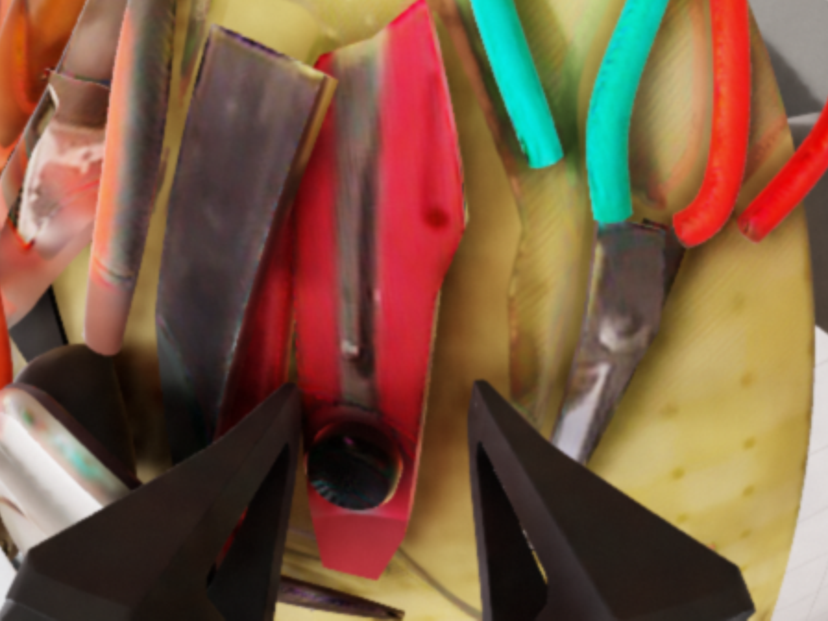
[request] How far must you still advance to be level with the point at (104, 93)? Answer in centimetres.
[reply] ~2.2 centimetres.
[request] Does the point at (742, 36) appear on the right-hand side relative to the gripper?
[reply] Yes.
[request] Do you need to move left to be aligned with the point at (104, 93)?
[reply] Yes.
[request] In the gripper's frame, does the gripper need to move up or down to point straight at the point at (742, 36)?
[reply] Up.
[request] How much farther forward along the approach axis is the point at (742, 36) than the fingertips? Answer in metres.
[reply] ~0.008 metres.
